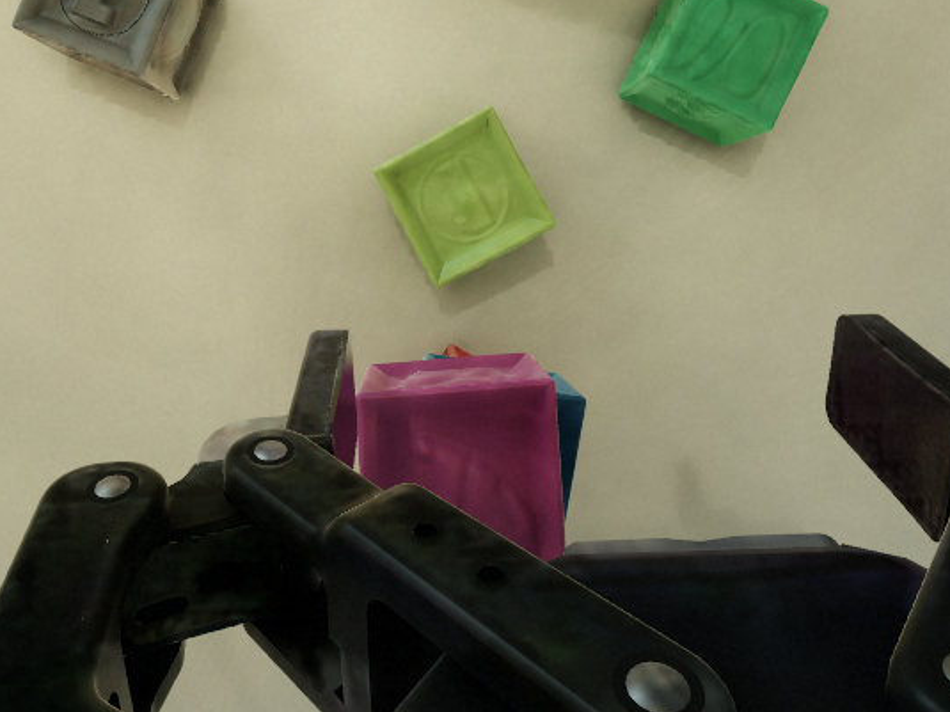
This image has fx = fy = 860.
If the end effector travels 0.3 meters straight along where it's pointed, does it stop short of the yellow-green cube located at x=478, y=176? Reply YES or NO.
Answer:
NO
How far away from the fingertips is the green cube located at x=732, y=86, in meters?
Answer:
roughly 0.212 meters
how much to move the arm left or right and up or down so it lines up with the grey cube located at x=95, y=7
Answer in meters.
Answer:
left by 0.159 meters / up by 0.051 meters
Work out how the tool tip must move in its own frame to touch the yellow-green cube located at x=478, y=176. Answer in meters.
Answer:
left by 0.007 meters / down by 0.012 meters / forward by 0.179 meters
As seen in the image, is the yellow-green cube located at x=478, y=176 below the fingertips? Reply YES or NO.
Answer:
NO
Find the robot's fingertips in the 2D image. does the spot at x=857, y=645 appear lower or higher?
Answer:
lower
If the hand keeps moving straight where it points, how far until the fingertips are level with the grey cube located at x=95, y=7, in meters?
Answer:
roughly 0.201 meters
